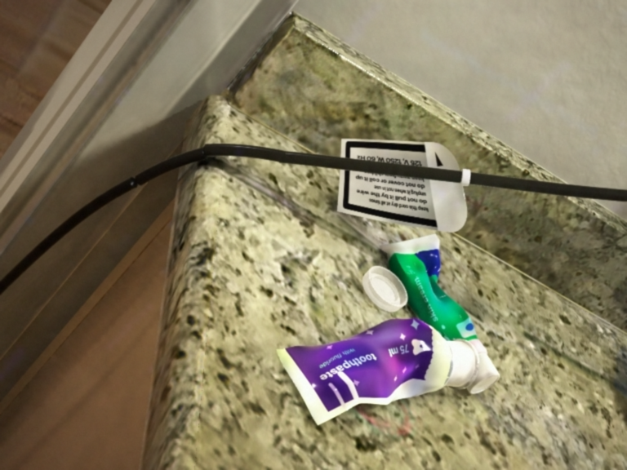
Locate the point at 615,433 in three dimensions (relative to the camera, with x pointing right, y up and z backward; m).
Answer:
(0.213, -0.140, -0.781)

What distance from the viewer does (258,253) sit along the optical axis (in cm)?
65.4

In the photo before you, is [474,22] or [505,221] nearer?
[474,22]

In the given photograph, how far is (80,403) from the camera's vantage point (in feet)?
2.546

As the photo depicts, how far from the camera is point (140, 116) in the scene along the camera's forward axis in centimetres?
75.1

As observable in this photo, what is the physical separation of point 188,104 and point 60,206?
0.135 m

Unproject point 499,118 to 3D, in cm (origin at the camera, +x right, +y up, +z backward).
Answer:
(12.9, 8.1, -76.7)

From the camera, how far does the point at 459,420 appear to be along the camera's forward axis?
0.675 metres

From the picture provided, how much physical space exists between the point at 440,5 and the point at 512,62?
0.067 metres

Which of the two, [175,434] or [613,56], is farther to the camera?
[613,56]

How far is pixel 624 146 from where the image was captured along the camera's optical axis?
784 millimetres

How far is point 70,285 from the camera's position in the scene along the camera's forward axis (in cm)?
87.3

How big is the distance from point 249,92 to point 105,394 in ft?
0.731

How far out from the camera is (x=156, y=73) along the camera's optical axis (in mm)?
727

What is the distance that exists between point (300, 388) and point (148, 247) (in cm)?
25.5

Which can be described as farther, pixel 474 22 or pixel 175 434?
pixel 474 22

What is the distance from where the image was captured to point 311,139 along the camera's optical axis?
0.754m
